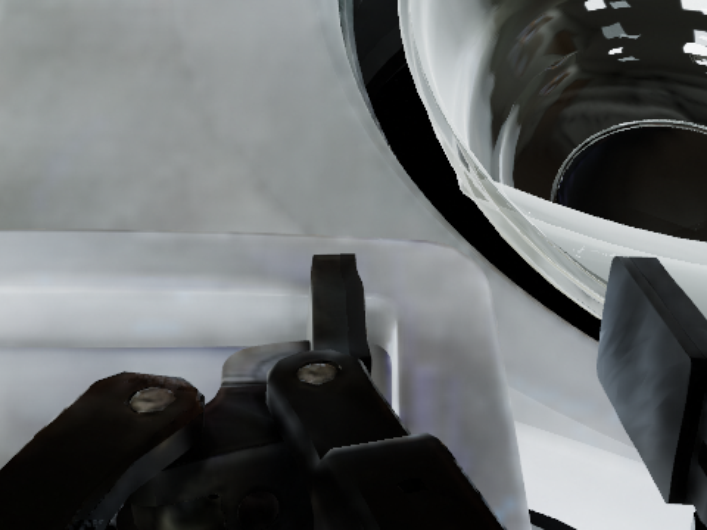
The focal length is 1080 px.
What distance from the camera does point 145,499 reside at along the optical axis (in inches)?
4.52

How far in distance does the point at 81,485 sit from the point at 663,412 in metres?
0.078

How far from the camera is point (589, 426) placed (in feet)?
0.899

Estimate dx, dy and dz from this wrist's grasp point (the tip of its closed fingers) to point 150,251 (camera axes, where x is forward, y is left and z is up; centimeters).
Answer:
(1.8, 5.6, 0.9)

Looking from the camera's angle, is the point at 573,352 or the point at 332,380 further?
the point at 573,352

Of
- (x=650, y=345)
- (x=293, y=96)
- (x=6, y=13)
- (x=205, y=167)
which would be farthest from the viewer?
(x=6, y=13)

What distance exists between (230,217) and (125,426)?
0.199m

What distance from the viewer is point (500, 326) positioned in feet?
0.962

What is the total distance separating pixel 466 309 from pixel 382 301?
0.015m

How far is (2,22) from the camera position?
0.366 meters

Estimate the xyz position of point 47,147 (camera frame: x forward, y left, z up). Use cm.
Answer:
(32.7, 9.3, 3.6)

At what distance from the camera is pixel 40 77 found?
347mm

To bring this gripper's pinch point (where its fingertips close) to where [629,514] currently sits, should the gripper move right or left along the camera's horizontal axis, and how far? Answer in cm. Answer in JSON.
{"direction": "right", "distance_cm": 5.2}

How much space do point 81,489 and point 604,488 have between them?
0.201 metres

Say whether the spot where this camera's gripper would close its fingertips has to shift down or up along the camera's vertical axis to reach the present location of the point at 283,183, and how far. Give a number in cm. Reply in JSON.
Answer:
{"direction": "up", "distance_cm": 3.1}

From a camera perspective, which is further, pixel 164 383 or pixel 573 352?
pixel 573 352

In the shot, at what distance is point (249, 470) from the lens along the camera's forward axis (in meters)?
0.118

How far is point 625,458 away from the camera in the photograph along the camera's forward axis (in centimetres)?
26.9

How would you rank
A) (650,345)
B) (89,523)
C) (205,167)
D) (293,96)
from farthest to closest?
1. (293,96)
2. (205,167)
3. (650,345)
4. (89,523)

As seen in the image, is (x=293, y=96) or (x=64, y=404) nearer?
(x=64, y=404)

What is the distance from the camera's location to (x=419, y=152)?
34.83 inches

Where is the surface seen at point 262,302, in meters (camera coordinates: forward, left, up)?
(0.189, 0.016, -0.007)

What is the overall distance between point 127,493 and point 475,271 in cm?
10.5

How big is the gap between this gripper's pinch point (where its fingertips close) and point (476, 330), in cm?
1.7

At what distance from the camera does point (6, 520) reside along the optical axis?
0.095 metres

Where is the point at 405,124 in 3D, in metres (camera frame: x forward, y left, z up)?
(0.848, -0.041, 0.111)

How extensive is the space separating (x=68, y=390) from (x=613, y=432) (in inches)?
5.79
